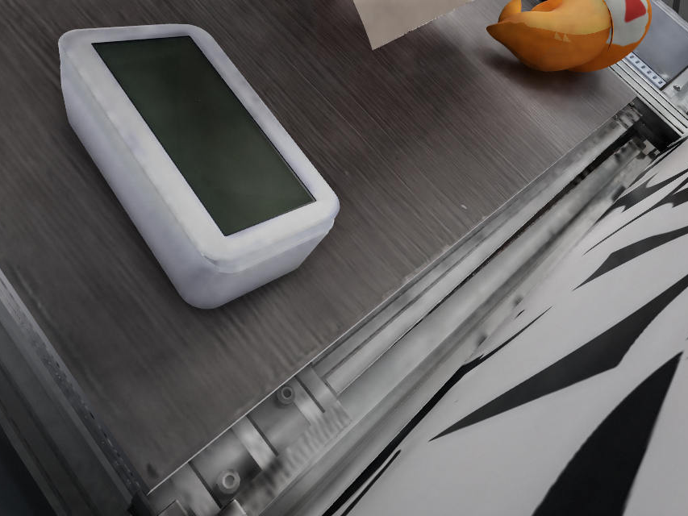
<question>Can you see whether the point at (679, 57) or the white digital clock at pixel (194, 117) is farther from the camera?</question>
<answer>Out of the point at (679, 57) and the white digital clock at pixel (194, 117), the one further from the camera is the point at (679, 57).</answer>
<question>Tell me if the point at (406, 86) is nearer to the camera than 90 centimetres. (yes/no)</question>
<answer>yes</answer>
<question>Pick the nearer of the point at (362, 376) and the point at (119, 482).</question>
<answer>Of the point at (362, 376) and the point at (119, 482), the camera is closer to the point at (119, 482).</answer>
